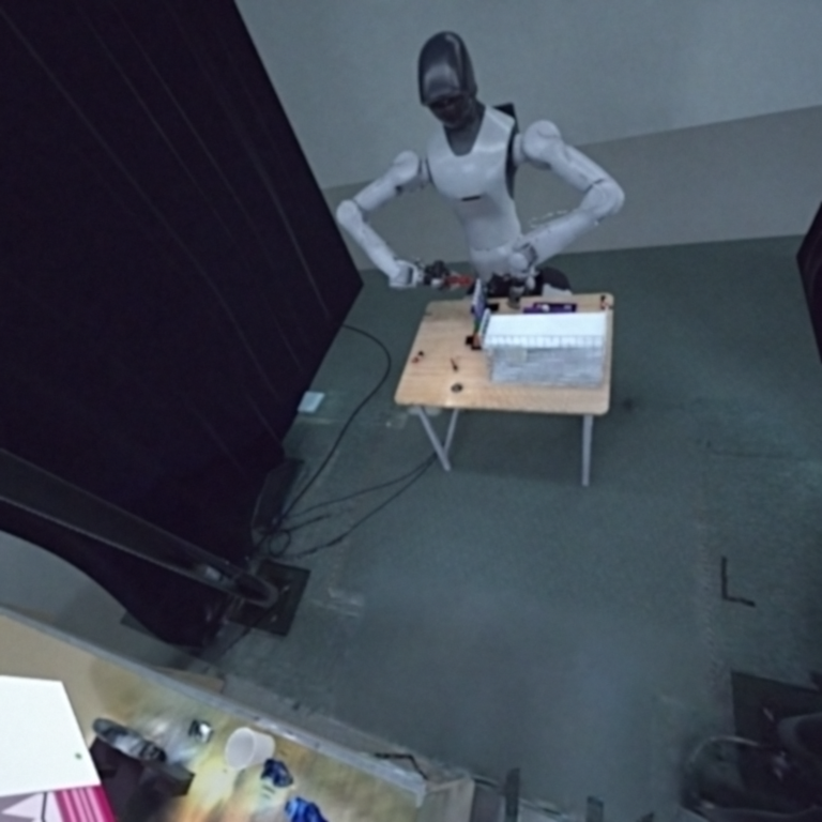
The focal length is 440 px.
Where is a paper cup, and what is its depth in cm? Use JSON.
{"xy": [259, 747], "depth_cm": 105.3}
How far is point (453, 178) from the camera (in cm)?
153.4
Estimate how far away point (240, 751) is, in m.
1.081
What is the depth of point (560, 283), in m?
2.389
